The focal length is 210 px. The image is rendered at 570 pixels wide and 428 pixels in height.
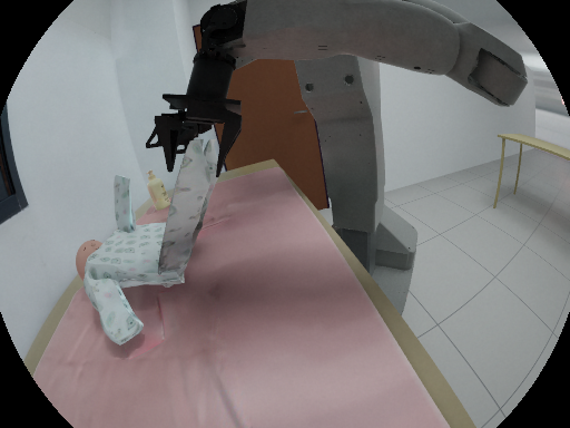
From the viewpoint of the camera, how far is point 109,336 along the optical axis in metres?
0.175

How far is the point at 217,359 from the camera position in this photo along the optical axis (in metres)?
0.193

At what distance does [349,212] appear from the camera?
70.4 centimetres

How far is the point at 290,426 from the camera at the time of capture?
11.6 centimetres

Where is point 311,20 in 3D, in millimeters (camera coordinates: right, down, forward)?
(29, -213, 157)

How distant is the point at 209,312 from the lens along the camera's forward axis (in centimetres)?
26.3

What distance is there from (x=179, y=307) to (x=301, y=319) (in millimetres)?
194

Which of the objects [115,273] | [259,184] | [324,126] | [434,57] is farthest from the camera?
[259,184]

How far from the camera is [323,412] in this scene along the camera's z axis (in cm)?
12.3

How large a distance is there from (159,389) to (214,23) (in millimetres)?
455

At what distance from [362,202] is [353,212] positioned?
5.4cm

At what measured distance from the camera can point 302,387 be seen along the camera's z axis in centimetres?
15.2

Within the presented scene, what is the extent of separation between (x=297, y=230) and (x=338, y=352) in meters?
0.268

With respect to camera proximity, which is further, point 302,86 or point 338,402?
point 302,86

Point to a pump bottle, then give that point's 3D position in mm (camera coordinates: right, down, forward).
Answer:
(155, 193), at (-536, -85, 739)

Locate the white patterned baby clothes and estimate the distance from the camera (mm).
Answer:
[95,263], 249 mm

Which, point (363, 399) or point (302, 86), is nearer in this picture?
point (363, 399)

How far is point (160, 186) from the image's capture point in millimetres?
753

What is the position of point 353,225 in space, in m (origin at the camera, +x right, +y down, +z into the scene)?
(0.246, 0.042, 0.718)
